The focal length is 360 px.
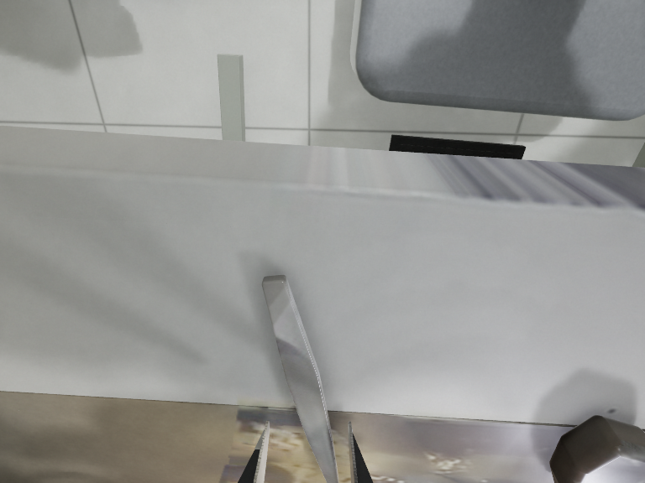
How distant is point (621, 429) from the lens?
0.12 meters

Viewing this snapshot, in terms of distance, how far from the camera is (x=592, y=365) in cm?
11.5

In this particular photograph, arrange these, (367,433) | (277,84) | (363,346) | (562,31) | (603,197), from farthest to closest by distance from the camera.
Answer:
(277,84) > (562,31) > (367,433) > (363,346) > (603,197)

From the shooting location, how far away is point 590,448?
12.1 cm

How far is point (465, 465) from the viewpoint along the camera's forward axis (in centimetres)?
14.5

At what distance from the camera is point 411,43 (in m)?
0.51

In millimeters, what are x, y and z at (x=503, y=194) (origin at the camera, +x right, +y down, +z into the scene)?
(45, -12, 90)

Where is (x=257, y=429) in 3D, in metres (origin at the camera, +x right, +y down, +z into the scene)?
(-0.024, 0.071, 0.136)

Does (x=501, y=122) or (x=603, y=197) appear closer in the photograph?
(x=603, y=197)

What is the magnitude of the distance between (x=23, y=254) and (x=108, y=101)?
0.86 m

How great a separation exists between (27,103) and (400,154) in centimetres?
101.5

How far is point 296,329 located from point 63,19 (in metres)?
0.93

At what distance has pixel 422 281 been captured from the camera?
100 mm

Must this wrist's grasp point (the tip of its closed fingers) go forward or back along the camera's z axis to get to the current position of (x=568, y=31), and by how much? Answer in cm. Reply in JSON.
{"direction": "forward", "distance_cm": 38.0}

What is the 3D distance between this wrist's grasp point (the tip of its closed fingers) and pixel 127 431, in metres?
0.07

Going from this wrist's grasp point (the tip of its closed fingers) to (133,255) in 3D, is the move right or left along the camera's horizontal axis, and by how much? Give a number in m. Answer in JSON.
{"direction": "left", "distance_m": 0.047}

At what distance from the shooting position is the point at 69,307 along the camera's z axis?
0.11 metres

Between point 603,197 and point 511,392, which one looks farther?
point 511,392

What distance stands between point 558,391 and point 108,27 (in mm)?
930

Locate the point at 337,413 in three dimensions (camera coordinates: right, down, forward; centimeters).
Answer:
(0.5, 6.2, 13.0)

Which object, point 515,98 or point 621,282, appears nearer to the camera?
point 621,282

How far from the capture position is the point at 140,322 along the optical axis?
11.1 centimetres

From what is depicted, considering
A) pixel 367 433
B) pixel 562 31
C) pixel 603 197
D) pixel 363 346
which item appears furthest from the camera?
pixel 562 31

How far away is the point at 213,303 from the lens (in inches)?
4.17

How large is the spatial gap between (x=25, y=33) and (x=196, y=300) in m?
0.96

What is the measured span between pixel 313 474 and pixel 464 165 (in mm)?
135

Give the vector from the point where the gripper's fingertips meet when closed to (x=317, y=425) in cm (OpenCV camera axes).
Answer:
(0.3, 0.5, 1.1)
